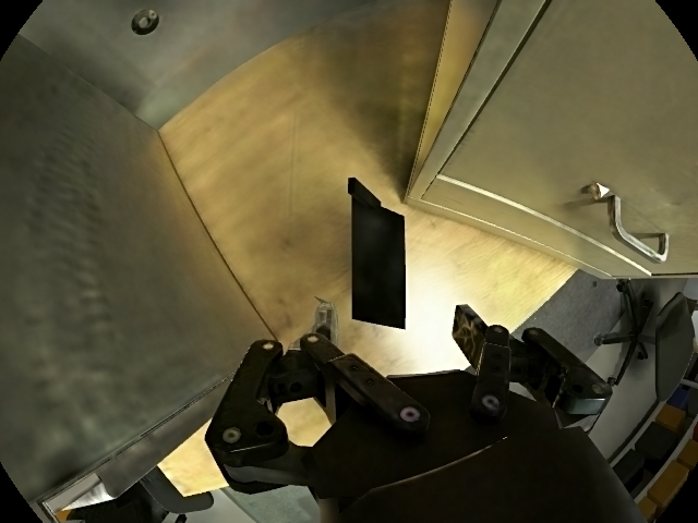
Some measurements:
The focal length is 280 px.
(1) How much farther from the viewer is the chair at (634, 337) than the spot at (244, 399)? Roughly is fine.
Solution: by 0.92 m
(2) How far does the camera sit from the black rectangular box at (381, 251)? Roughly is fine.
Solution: About 0.22 m.
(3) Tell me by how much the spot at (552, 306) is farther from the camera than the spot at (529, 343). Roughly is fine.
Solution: The gap is 1.08 m.
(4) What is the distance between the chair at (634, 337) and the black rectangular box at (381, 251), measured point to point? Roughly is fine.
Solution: approx 1.94 m
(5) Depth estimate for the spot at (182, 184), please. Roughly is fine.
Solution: 0.39 m, roughly.
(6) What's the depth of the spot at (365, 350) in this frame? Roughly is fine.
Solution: Roughly 0.36 m from the viewpoint.
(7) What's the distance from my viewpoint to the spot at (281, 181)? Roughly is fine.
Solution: Approximately 0.38 m.
